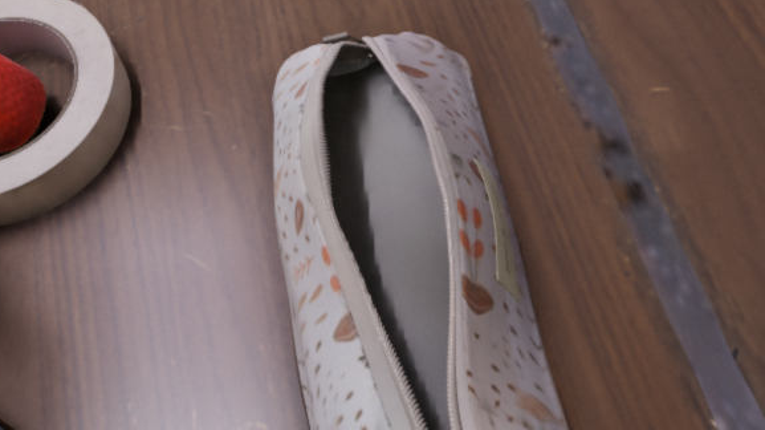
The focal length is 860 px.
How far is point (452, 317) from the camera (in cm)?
29.1
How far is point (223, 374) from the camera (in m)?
0.33
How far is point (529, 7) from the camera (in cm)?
40.9
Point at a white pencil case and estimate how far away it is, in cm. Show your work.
Pixel: (395, 186)
Endpoints: (283, 274), (511, 217)
Span in pixels = sqrt((511 - 283)^2 + (274 - 217)^2) = 235 px
Physical span: about 9.0 cm
Depth = focal length * physical span / span in pixels = 860 * 9.0 / 235 = 32.9 cm
